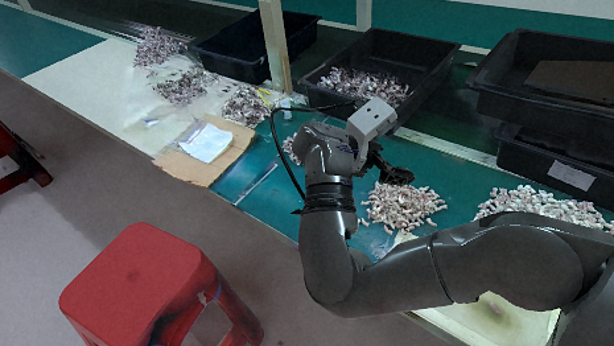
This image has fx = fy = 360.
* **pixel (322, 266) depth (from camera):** 397 mm.
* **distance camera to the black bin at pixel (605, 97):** 755 mm.
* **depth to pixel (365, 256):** 427 mm.
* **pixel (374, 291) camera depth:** 371 mm.
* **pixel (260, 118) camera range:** 1026 mm.
